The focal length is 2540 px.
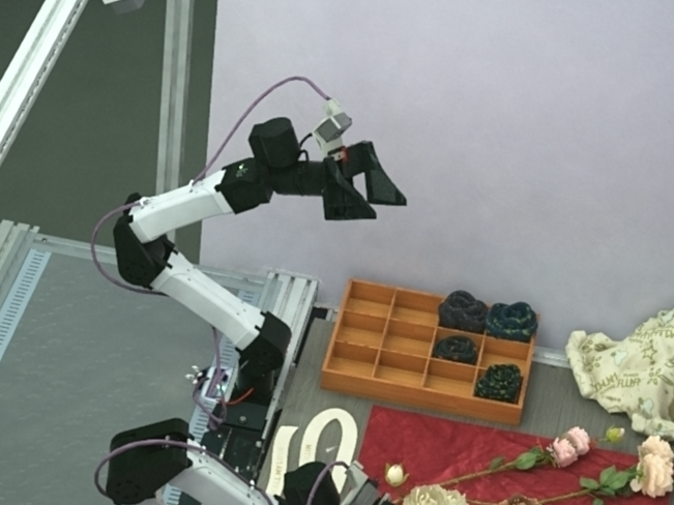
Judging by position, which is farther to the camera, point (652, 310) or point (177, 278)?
point (652, 310)

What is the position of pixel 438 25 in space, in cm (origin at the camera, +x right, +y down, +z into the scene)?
(16.8, -37.7, 421.0)

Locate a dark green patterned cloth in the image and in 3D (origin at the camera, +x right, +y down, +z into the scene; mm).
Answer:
(503, 386), at (283, 228, 4316)

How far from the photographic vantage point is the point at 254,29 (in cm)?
429.1

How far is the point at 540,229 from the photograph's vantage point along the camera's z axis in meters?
4.419

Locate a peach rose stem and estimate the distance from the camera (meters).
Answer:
[653, 478], 4.195 meters

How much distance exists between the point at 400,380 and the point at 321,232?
317 mm

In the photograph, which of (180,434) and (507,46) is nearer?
(180,434)

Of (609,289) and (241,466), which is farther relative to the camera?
(609,289)

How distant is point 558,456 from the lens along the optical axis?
4245 mm

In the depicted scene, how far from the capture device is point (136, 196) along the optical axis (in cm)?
419.0

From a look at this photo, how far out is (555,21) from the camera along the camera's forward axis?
13.644ft

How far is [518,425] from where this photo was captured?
4335 mm

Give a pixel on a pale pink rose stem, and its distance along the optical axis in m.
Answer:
(577, 446), 4.262 m

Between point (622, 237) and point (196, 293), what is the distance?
0.755 m

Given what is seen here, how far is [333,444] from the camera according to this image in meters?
4.264

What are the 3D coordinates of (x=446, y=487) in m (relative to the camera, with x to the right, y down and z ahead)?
(0.181, 0.389, 4.200)

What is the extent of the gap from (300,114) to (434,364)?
1.610 feet

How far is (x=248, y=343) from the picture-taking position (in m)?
4.244

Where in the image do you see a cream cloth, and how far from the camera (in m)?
(633, 378), 4.368 m

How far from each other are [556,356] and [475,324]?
171mm
